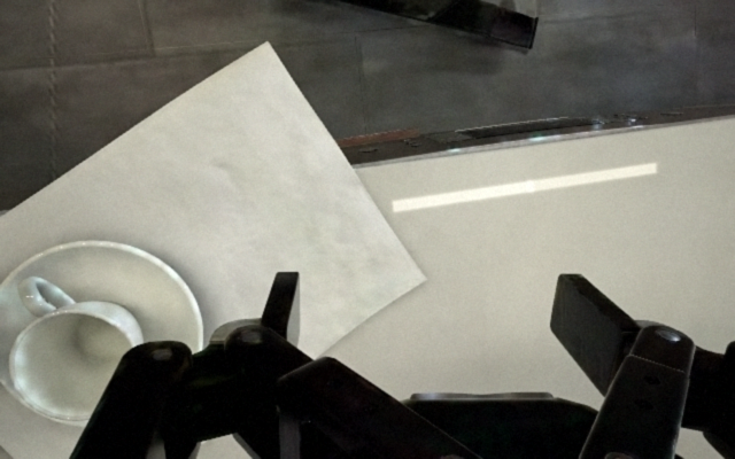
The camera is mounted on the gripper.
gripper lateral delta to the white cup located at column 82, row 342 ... Left 18.7 centimetres
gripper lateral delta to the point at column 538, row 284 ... Right 11.8 centimetres
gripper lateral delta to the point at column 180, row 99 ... Left 12.3 centimetres
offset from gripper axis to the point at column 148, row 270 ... Left 14.4 centimetres, down 4.4 centimetres
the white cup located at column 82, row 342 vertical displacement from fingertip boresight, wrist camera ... Down 8.7 centimetres
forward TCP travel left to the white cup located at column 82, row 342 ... 10.9 centimetres
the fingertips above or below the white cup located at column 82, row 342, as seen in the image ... Above
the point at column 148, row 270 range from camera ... 29.0 centimetres
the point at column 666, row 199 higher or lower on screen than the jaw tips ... Higher
